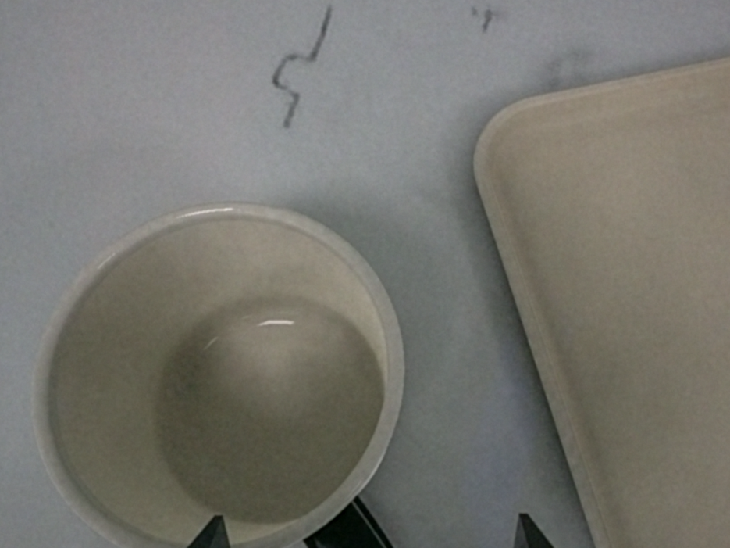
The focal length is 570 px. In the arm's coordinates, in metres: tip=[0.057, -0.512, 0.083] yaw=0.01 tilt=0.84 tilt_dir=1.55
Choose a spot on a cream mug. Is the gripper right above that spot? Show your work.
Cream mug: pixel (162, 336)
Going straight down, the gripper lands at: (378, 508)
Error right in the image ~ -0.076 m
Error up in the image ~ 0.059 m
Image right, in the arm's axes = (cos(yaw), sin(yaw)) = (cos(0.01), sin(0.01)) = (1.000, 0.010)
Image up, in the arm's axes = (-sin(yaw), cos(yaw)) = (-0.010, 1.000)
Move = error right * image right + error up * image up = -0.076 * (1.000, 0.010) + 0.059 * (-0.010, 1.000) = (-0.077, 0.058) m
Target = tip + move = (0.057, -0.512) + (-0.077, 0.058) = (-0.020, -0.454) m
Length of the move = sqrt((-0.077)**2 + 0.058**2) = 0.096 m
Lined up (within 0.02 m)? 0.096 >= 0.02, so no
